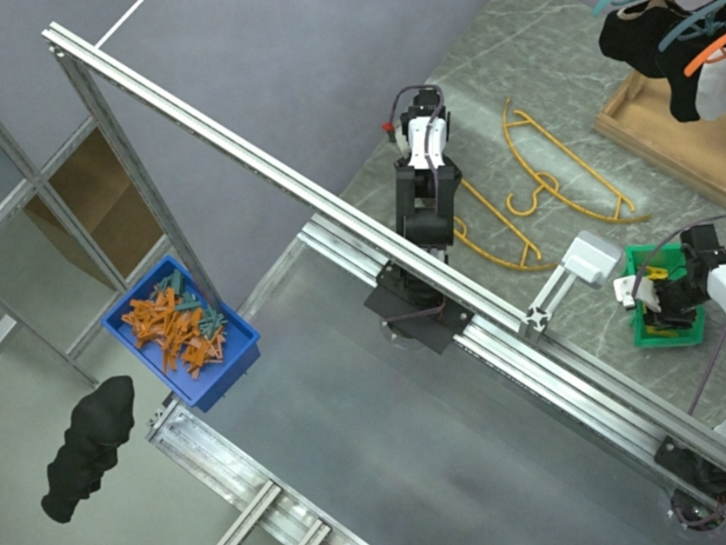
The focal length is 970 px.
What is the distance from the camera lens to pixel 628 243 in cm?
191.6

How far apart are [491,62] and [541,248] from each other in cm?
44.5

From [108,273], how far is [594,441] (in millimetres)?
1345

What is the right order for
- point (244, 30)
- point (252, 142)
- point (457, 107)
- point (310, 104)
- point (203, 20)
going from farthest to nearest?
point (457, 107) > point (310, 104) > point (252, 142) > point (244, 30) > point (203, 20)

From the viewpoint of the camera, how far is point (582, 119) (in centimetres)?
202.6

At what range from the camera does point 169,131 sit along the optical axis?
1.353 m

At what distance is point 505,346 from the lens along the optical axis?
186.2 centimetres

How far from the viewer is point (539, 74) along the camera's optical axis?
6.801 ft

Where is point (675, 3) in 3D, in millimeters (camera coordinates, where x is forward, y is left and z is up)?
(1702, -544, 469)

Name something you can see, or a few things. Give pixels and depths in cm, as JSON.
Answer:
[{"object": "orange hanger", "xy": [720, 43], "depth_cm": 154.0}, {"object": "yellow hanger", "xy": [529, 268], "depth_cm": 189.7}]

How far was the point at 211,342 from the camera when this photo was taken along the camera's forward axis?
179.1 centimetres

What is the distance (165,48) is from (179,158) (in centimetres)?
21.7

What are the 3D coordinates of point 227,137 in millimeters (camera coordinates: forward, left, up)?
(982, 138, 137)

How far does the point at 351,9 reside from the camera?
1626 mm

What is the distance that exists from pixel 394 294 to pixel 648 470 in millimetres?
570

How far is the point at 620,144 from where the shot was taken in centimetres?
199.0

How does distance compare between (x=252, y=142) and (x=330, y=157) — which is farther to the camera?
(x=330, y=157)

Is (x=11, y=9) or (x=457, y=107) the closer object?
(x=11, y=9)
